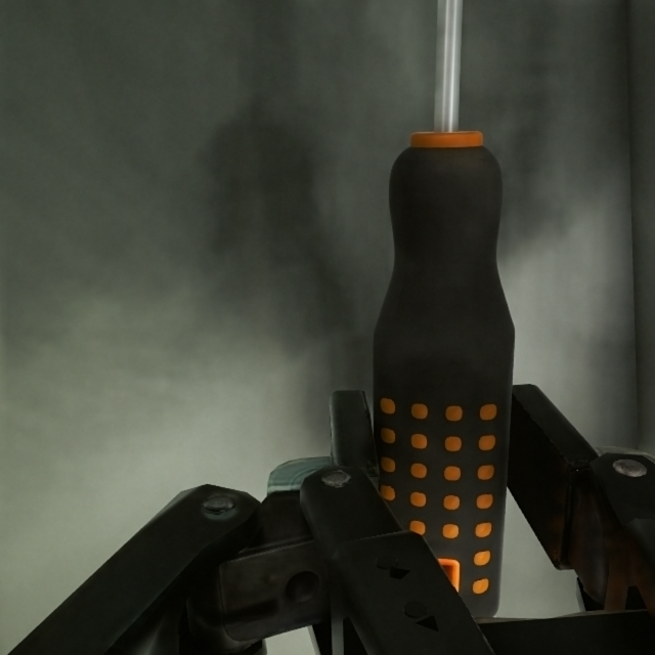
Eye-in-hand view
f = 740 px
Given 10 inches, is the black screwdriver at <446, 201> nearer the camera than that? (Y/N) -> Y
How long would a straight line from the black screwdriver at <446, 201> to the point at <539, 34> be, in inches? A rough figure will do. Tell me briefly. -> 3 inches
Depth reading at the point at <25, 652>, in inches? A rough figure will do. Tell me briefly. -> Estimated at 3 inches.
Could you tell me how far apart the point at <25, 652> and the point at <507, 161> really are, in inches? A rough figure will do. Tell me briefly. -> About 6 inches.
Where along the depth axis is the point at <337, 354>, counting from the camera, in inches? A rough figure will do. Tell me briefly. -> It's about 8 inches away.
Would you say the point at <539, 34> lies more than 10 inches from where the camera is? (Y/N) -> N
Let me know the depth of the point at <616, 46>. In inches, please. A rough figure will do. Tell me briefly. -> Around 7 inches.
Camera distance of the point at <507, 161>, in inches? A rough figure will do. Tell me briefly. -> The point at <507, 161> sits about 7 inches away.
